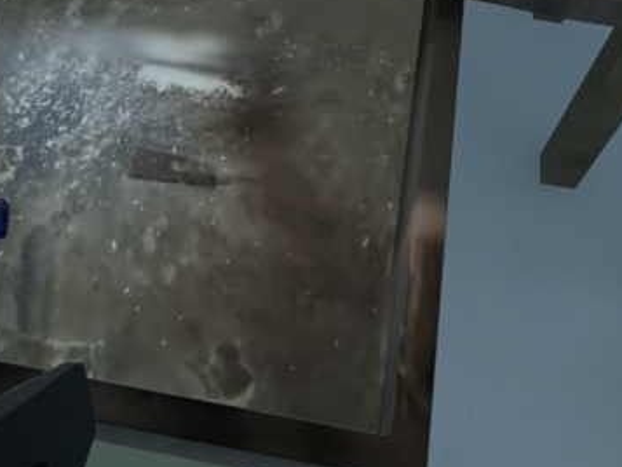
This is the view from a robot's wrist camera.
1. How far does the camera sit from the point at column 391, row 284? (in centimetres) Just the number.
44.3
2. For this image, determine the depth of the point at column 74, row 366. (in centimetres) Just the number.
11.2
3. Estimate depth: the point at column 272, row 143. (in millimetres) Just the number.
482
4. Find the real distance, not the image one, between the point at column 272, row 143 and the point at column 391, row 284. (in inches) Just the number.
5.0
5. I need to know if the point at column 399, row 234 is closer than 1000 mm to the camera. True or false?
true
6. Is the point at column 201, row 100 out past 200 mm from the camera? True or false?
true
